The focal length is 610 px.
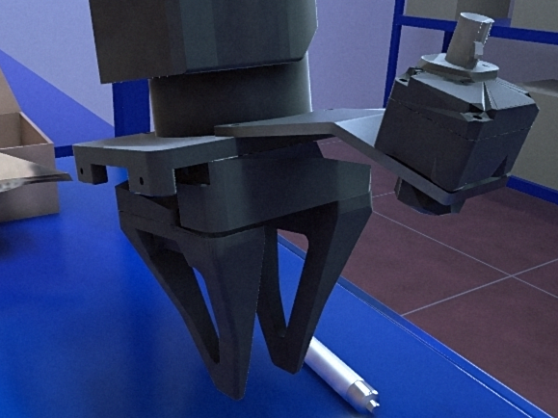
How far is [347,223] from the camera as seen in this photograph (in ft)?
0.722

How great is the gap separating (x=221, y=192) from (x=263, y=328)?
9.5cm

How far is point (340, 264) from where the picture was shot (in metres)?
0.230

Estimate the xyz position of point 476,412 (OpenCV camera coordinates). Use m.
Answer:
(0.090, 0.094, 0.293)

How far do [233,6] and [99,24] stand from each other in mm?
54

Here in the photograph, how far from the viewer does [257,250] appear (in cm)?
19.5

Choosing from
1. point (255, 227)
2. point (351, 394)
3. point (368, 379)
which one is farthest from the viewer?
point (368, 379)

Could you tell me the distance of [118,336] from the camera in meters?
0.328

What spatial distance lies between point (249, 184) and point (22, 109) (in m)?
0.720

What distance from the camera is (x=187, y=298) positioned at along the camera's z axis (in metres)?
0.232

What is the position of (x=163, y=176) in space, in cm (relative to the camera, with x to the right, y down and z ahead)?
(-3.3, -0.9, 17.1)

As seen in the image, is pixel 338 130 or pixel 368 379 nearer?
pixel 338 130

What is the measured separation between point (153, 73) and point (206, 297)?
0.212 metres

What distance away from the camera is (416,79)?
0.473 ft

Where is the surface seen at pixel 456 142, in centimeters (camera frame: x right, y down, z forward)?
(3.8, -1.5, 14.0)

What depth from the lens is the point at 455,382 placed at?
313 mm

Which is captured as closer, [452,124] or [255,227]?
[452,124]

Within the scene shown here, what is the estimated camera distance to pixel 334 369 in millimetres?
296

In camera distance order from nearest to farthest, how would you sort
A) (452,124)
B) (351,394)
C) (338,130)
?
1. (452,124)
2. (338,130)
3. (351,394)

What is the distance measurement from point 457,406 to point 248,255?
158 mm

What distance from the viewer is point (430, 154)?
146 mm
